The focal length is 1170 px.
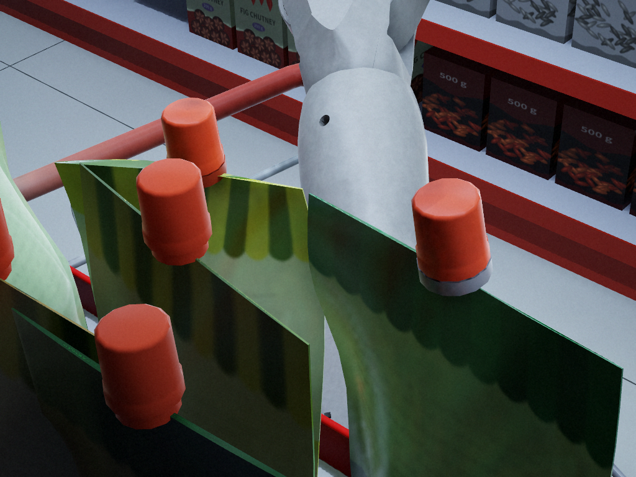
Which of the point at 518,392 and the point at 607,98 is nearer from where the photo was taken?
the point at 518,392

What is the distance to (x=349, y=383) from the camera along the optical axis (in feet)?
1.190

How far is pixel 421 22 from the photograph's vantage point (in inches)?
91.55

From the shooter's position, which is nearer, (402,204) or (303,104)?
(402,204)

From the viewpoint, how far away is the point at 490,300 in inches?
10.82

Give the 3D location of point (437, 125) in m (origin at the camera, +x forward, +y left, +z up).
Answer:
(2.571, -0.263, 0.248)

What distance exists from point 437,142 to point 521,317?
91.00 inches

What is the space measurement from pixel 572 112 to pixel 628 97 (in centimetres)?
22.6

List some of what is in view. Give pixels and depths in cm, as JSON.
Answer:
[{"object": "dark green pouch", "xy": [417, 366], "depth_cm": 30.9}]

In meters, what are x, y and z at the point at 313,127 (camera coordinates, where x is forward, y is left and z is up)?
(0.929, 0.003, 0.088)

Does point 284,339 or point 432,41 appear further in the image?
point 432,41

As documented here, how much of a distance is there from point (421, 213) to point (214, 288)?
0.059 meters

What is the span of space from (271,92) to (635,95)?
1.056 metres

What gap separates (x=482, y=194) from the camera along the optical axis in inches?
96.34

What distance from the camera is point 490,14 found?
233.1 cm

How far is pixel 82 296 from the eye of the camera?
505 millimetres

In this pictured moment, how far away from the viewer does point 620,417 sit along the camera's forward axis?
82.74 inches

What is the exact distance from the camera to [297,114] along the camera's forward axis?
107.08 inches
